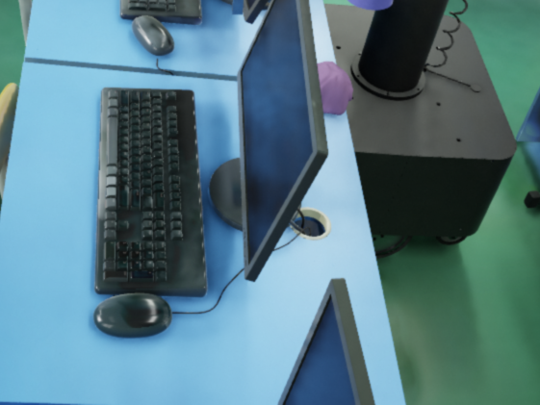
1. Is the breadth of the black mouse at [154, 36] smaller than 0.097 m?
yes
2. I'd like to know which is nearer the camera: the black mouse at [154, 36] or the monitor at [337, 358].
the monitor
